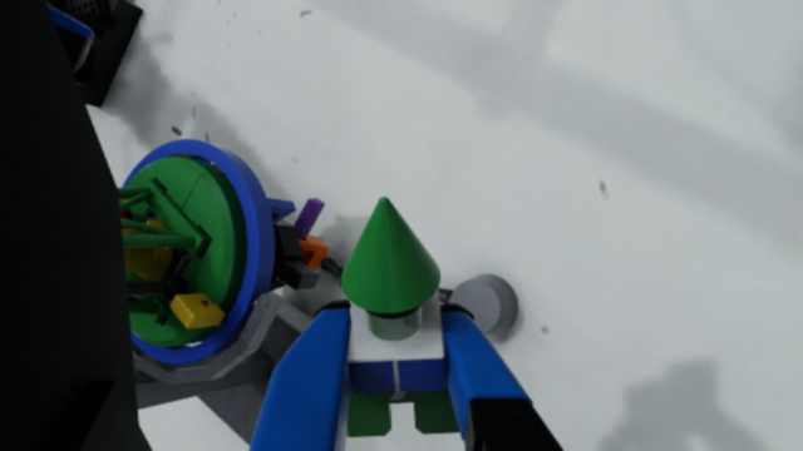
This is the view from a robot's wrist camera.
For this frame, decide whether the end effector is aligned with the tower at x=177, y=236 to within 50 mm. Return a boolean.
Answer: False
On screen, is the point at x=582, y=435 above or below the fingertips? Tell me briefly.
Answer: In the 2D image, the point at x=582, y=435 is below the fingertips.
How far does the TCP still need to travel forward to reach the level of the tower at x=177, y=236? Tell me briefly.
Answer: Close to 80 mm.
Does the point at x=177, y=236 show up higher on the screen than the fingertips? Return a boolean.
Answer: True.
